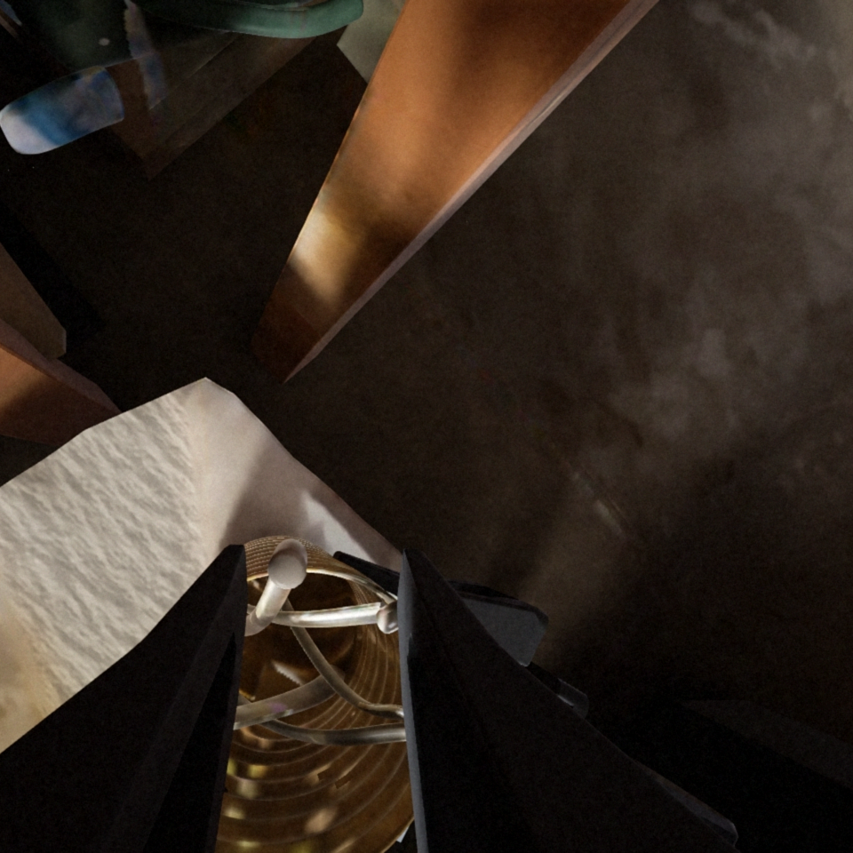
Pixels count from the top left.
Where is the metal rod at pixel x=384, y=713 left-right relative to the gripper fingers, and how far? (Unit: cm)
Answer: right: 1.7 cm
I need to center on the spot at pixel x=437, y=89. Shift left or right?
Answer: right
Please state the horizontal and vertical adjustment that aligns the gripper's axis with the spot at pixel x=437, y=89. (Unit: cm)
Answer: right: 3.6 cm, up: 7.0 cm
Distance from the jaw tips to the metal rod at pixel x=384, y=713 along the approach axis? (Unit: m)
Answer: 0.038 m
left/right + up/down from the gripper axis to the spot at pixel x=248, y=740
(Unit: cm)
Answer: left: 3.7 cm, down: 17.5 cm
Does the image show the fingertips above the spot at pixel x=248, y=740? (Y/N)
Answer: Y
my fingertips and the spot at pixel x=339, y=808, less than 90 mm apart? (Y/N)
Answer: N
